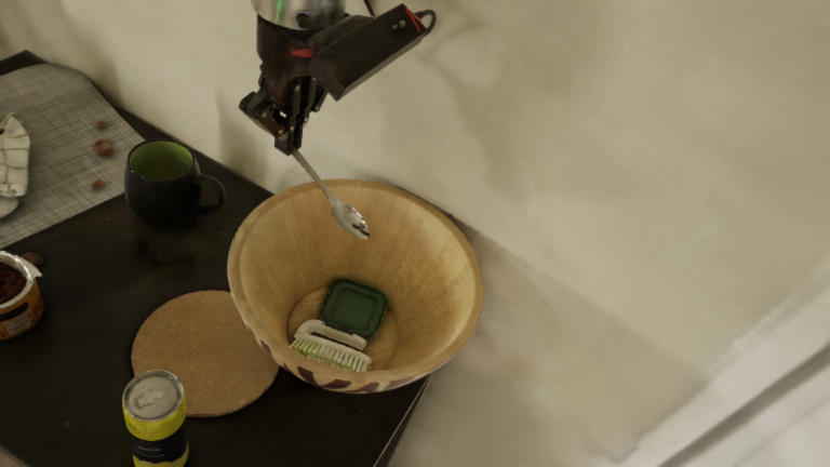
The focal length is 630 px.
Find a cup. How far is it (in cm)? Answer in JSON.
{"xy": [165, 167], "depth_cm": 94.4}
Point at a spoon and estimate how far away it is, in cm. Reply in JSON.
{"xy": [343, 215], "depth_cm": 75.0}
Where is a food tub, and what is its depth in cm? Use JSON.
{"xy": [14, 320], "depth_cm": 75.0}
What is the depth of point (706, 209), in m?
0.681
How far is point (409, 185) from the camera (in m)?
0.872
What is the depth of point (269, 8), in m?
0.553
